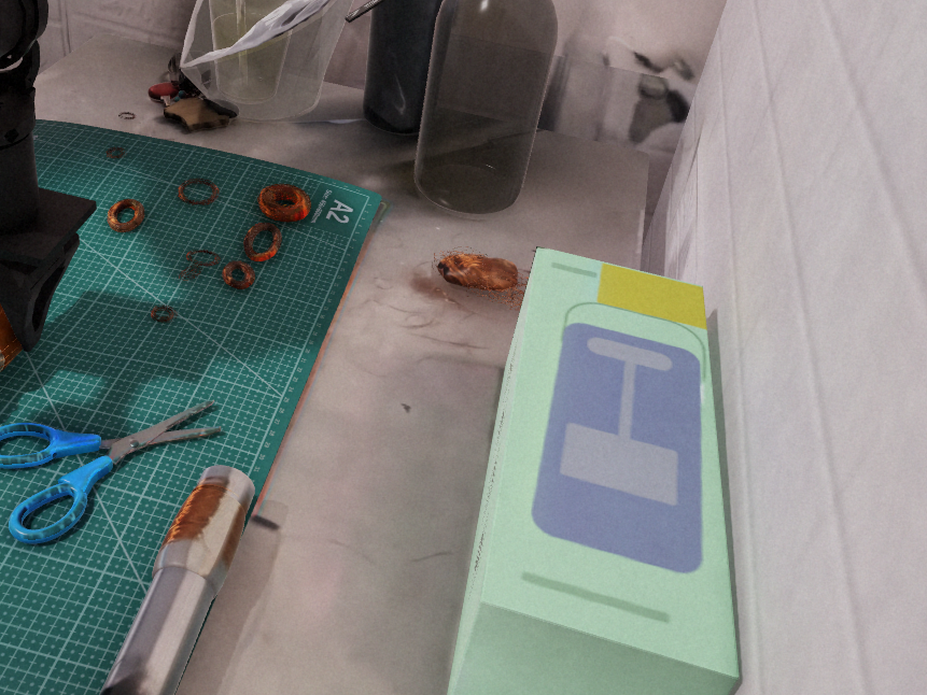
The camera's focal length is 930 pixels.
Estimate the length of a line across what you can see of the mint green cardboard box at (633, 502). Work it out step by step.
True span ~ 12.4 cm
Edges: (485, 476), (724, 519)
Span in pixels = sqrt((724 - 485)**2 + (519 - 476)**2) = 243 px
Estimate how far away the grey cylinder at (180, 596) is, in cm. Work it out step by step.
True span ~ 3.2 cm
Edges: (150, 583), (208, 608)
Span in pixels = sqrt((208 - 150)**2 + (608 - 583)**2) = 63 px
Distance = focal length * true span / span in pixels = 930 * 3.2 / 63 = 47.2 cm
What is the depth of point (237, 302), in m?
0.683
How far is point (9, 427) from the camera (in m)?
0.554
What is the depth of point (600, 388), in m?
0.500
